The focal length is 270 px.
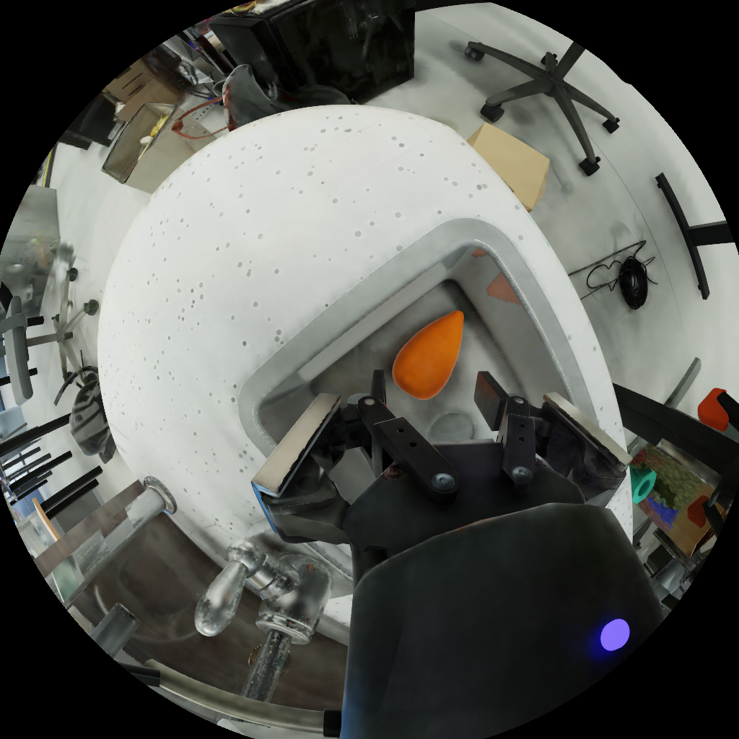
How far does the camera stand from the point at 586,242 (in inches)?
22.33

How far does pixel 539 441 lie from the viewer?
11.3 cm

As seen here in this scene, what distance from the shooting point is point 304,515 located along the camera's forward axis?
0.07 metres

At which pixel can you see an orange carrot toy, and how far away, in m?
(442, 339), 0.168 m

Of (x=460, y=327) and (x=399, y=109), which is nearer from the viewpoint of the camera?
(x=460, y=327)

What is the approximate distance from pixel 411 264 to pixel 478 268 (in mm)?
46

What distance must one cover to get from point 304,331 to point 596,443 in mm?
145

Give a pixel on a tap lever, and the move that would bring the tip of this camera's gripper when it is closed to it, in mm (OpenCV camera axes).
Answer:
(245, 561), offset (-113, 108, -52)

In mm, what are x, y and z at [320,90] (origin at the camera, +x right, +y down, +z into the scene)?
(-116, -654, 370)

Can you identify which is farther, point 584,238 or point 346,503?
point 584,238

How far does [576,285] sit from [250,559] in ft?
3.02

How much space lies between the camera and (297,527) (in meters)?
0.07

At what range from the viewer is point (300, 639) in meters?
0.10

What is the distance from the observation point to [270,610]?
0.338 ft

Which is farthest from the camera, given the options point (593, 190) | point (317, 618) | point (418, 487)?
point (593, 190)

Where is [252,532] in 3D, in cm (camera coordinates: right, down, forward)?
(-8.5, 11.9, 15.6)

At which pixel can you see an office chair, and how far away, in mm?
(493,107), 450 mm

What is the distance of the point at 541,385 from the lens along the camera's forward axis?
0.15 meters

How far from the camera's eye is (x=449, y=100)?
1.663 ft

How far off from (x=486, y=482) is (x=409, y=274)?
95 millimetres
